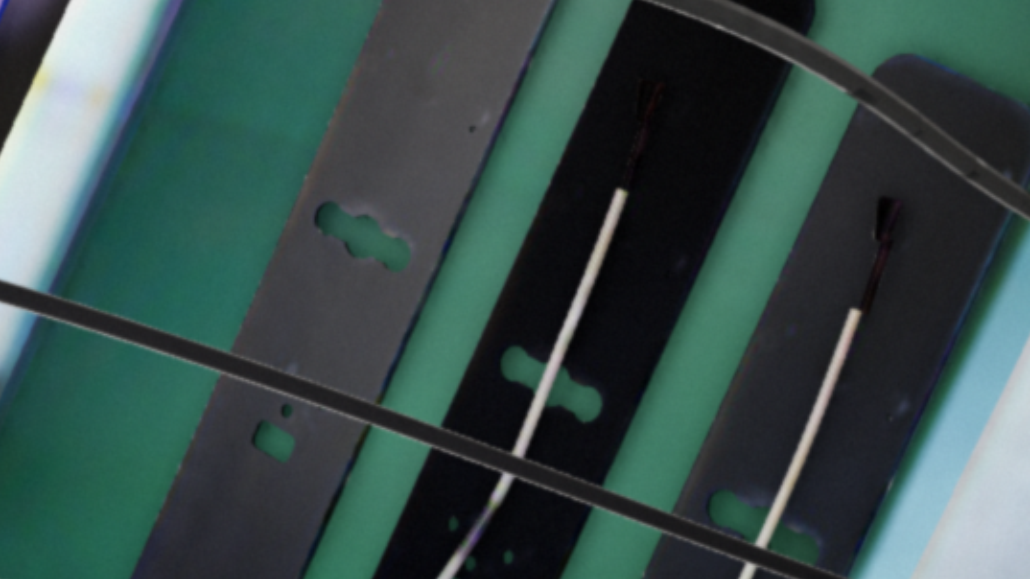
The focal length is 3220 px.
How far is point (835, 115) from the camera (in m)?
1.215
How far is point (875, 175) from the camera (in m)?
1.196
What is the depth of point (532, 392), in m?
1.256
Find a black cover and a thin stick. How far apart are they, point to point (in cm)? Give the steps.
Black cover: at (931, 246), depth ~ 118.2 cm
Thin stick: at (645, 108), depth ~ 124.2 cm
Gap across the image ~ 11.3 cm
Depth gap = 124.2 - 118.2 = 6.0 cm
Total distance = sqrt(gap across the image**2 + depth gap**2) = sqrt(11.3**2 + 6.0**2) = 12.8 cm
